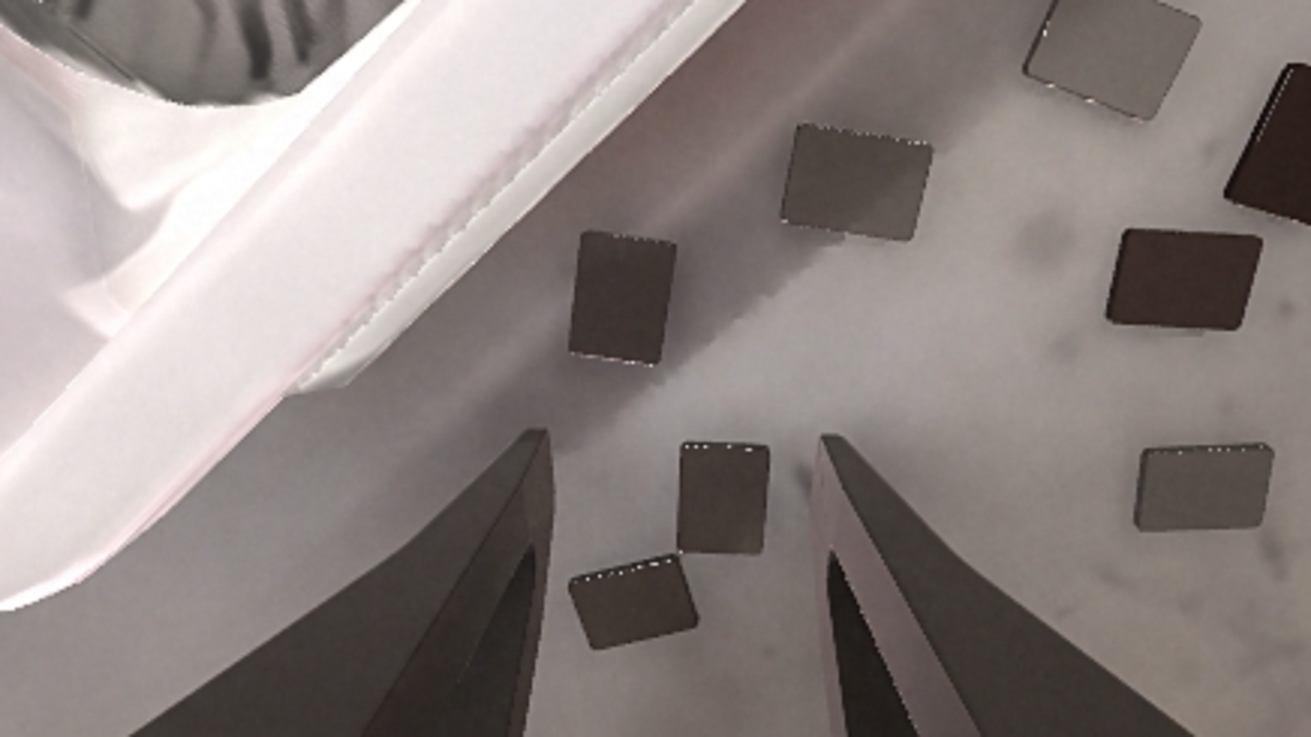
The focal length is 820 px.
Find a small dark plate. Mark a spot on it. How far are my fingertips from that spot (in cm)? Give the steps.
Where the fingertips would meet: pixel (683, 466), depth ≈ 11.2 cm
Small dark plate: pixel (714, 494), depth ≈ 12.5 cm
Ahead = object depth − fingertip depth = 12.5 − 11.2 = 1.3 cm
Right of the fingertips ≈ 0.5 cm
Down from the fingertips ≈ 0.7 cm
Distance = √(ahead² + right² + down²) = √(1.3² + 0.5² + 0.7²) = 1.6 cm
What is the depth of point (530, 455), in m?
0.098
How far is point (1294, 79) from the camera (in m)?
0.105
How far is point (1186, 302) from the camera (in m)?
0.114
